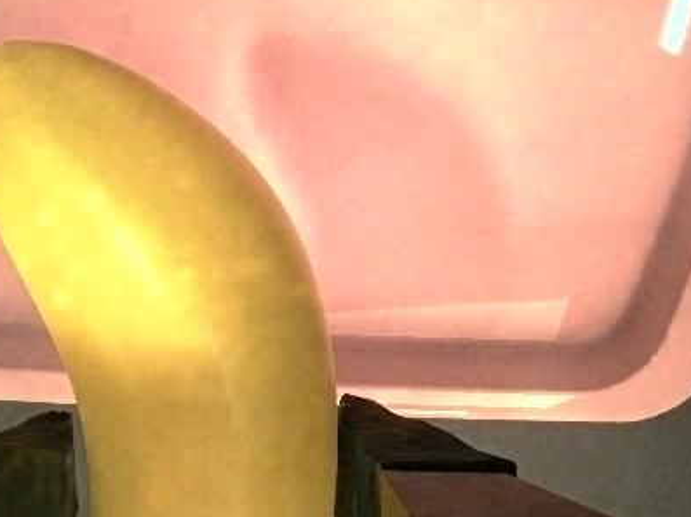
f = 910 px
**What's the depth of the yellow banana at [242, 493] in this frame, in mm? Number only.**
90

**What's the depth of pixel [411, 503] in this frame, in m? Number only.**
0.072

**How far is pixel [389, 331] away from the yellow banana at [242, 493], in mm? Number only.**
85

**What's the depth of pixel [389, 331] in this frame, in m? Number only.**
0.172

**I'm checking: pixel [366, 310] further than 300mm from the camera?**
No.

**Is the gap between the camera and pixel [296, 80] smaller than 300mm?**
Yes.

